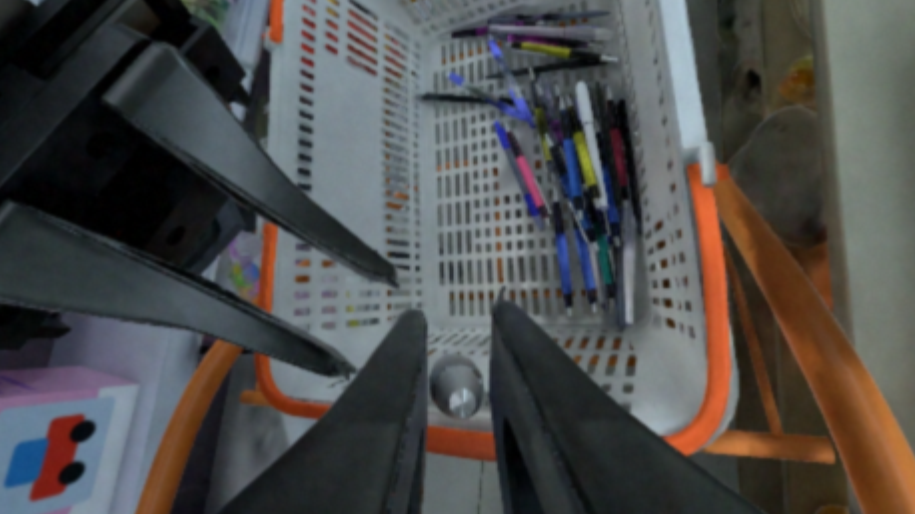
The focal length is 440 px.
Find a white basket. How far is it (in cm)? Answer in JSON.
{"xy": [350, 97], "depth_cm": 48.4}
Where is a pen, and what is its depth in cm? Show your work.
Pixel: (540, 41)
Opposite edges: (491, 35), (605, 46)
Apparent size = sqrt((605 - 491)**2 + (46 - 35)**2) = 115 px
True size ~ 14.2 cm
Distance = focal length * true size / apparent size = 440 * 14.2 / 115 = 54.3 cm
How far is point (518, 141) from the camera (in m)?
0.527
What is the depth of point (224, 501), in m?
1.203
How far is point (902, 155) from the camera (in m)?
0.233
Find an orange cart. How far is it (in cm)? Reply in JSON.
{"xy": [852, 421], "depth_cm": 17.6}
